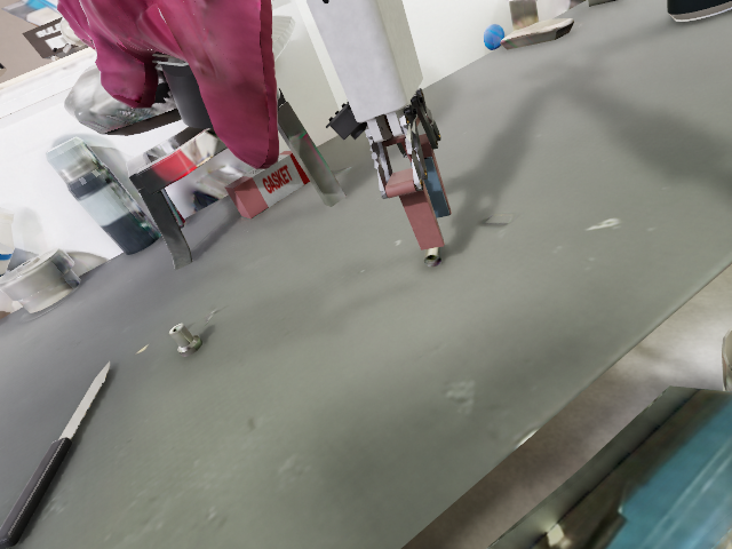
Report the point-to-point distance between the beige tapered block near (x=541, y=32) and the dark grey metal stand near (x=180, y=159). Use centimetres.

82.4 centimetres

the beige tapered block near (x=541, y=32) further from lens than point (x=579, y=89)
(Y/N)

Y

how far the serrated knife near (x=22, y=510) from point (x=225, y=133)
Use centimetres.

36.7 centimetres

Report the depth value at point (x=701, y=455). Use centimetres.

62.6 centimetres

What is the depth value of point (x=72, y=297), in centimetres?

73.3 centimetres

